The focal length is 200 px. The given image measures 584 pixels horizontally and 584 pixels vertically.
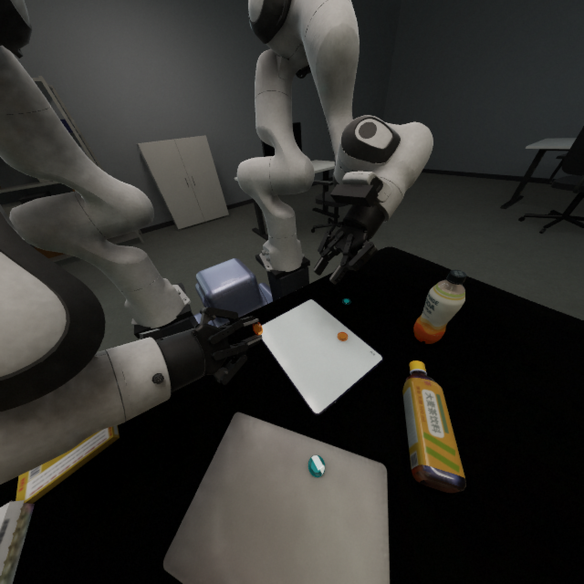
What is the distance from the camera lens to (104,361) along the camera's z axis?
8.51 inches

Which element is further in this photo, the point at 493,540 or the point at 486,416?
the point at 486,416

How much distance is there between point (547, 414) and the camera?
384 mm

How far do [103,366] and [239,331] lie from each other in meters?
0.406

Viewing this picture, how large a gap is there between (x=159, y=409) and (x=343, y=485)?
1.364 ft

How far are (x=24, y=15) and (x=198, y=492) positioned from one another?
2.308 ft

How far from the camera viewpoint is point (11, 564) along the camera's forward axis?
29.7cm

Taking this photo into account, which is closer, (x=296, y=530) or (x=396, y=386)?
(x=296, y=530)

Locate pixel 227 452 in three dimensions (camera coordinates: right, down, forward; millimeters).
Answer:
(-122, 303, 376)

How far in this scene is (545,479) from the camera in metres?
0.320

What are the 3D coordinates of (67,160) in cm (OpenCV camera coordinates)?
(-42.0, -24.7, 37.3)

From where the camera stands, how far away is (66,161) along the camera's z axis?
37.1 cm

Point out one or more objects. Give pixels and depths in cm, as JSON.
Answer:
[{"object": "yellow capped drink bottle", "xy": [431, 459], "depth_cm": 30.5}, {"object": "whiteboard", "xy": [326, 370], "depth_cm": 48.8}, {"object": "black capped drink bottle", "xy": [435, 313], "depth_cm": 45.0}]

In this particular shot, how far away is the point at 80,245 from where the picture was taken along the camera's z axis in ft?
1.478

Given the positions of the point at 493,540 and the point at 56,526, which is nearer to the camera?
the point at 493,540

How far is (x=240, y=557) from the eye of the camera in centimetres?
28.0

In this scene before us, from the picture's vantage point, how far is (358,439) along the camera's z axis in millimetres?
382

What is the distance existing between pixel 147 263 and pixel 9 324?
52.5cm
